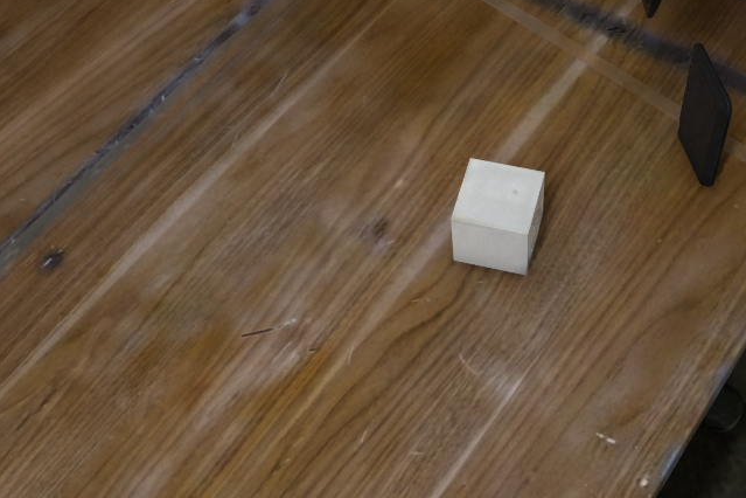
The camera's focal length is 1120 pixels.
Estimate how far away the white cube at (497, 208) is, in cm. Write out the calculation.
True span ≈ 7.3 cm
Edge pixels: (486, 266), (507, 164)
Apparent span = √((507 − 486)² + (266 − 164)²) = 104 px
Distance from the camera = focal length × true span / apparent span = 1120 × 7.3 / 104 = 78.6 cm
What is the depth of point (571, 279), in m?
0.79
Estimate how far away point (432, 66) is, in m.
0.91
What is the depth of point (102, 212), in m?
0.84
